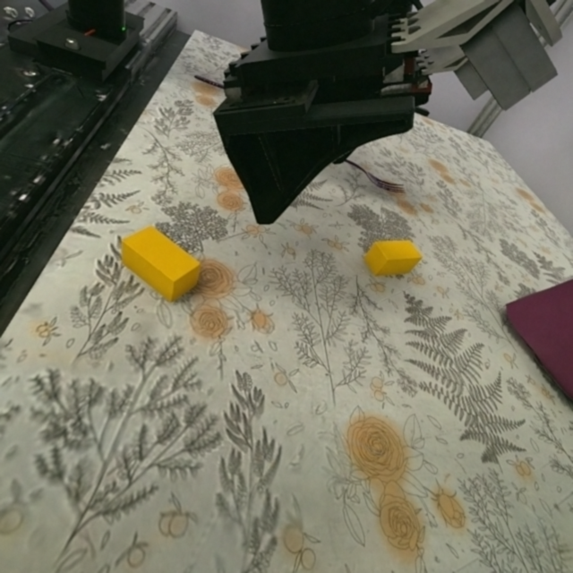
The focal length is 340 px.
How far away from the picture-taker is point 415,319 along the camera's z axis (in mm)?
324

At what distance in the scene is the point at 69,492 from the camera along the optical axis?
0.533 feet

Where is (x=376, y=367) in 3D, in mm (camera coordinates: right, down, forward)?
(71, 64, 271)

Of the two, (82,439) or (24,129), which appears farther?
(24,129)

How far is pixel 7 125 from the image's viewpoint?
0.306 meters

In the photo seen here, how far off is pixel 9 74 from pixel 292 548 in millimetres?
486

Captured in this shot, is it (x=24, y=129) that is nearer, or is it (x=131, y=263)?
(x=131, y=263)

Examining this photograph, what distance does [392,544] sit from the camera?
0.194 m

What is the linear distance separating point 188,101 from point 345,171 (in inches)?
8.99

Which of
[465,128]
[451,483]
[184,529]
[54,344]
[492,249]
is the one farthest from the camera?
[465,128]

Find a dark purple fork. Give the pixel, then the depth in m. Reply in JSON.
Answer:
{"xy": [372, 178], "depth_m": 0.442}

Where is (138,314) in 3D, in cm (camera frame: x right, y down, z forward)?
(-10.1, 1.9, 23.3)

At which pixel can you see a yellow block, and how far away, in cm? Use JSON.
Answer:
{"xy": [143, 259], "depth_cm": 23.5}

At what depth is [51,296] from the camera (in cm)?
22.1

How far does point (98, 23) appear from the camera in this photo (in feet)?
1.358

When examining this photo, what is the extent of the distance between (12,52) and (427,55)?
1.467ft

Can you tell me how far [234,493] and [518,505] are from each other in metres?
0.198

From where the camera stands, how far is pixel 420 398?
0.266m

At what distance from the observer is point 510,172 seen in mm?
727
